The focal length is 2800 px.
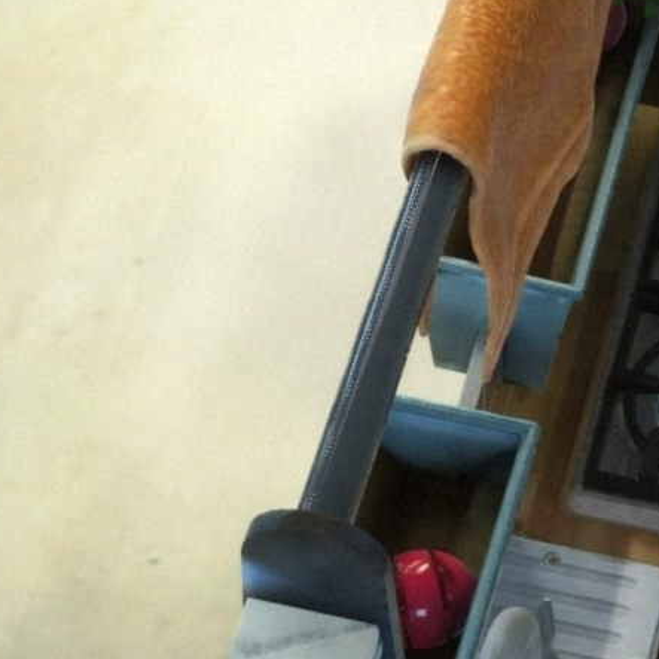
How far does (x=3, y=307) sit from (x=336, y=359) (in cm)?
29.9

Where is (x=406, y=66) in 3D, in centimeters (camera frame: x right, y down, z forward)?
(7.1, -24.3, 258.0)

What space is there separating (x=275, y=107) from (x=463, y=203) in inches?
40.17

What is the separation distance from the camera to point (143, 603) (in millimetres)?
2251

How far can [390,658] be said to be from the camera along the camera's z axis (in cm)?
104.2

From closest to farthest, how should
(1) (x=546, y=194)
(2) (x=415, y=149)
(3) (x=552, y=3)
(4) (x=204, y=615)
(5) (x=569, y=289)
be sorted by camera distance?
1. (2) (x=415, y=149)
2. (3) (x=552, y=3)
3. (1) (x=546, y=194)
4. (5) (x=569, y=289)
5. (4) (x=204, y=615)

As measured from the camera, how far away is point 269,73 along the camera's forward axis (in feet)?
8.479

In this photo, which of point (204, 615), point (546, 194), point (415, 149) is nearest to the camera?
point (415, 149)

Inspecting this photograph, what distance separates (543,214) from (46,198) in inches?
50.13

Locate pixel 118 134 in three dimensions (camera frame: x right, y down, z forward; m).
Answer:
(-0.193, -0.178, 2.550)

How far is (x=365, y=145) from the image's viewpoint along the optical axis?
2.526m

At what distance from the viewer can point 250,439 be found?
2.341 meters

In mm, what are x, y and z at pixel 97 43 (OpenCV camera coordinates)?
(-218, -268, 2619)

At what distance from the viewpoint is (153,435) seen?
92.47 inches

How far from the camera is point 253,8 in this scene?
263.5cm

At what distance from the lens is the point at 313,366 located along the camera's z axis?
238.2cm

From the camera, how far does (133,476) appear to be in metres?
2.325

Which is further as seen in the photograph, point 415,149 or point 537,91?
point 537,91

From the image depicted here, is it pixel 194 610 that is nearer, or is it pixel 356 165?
pixel 194 610

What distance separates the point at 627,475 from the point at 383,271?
21.86 inches

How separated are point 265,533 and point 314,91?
160.1 cm

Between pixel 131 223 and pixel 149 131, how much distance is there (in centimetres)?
10.8

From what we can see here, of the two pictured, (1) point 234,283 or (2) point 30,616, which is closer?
(2) point 30,616
